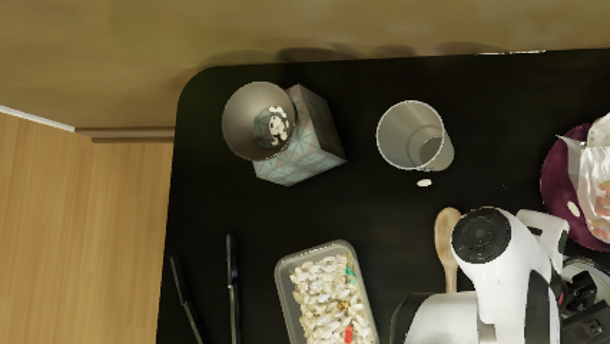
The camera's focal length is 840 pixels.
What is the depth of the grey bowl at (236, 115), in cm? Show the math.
Actual size ≈ 12.3 cm
Opposite edges: (260, 81), (260, 161)
Apparent size = 161 - 81 = 80 px
Depth = focal length × actual size / apparent size = 840 × 12.3 / 80 = 129.2 cm
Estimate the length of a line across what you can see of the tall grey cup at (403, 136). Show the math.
Actual size ≈ 10.4 cm
Opposite edges: (376, 136), (449, 136)
Apparent size = 449 - 376 = 73 px
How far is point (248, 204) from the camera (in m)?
1.432
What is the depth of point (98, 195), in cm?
237.1
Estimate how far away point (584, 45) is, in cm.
127.4
